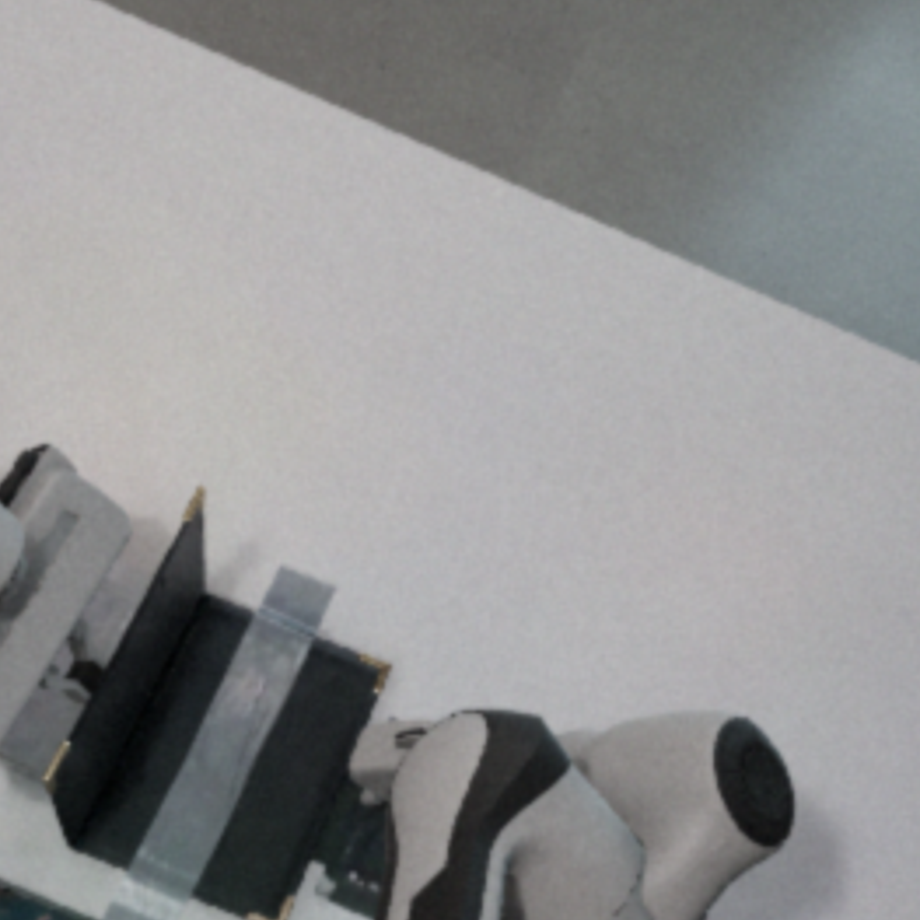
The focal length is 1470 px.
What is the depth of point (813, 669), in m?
1.243
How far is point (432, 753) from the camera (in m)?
0.734
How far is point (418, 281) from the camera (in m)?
1.325
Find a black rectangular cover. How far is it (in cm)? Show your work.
Position in the image: (320, 715)
Edge pixels: (236, 915), (345, 647)
Apparent span = sqrt((345 - 236)**2 + (915 - 647)**2) = 289 px
Real span ~ 22.7 cm
Depth = focal length * real span / apparent span = 1470 * 22.7 / 289 = 115.5 cm
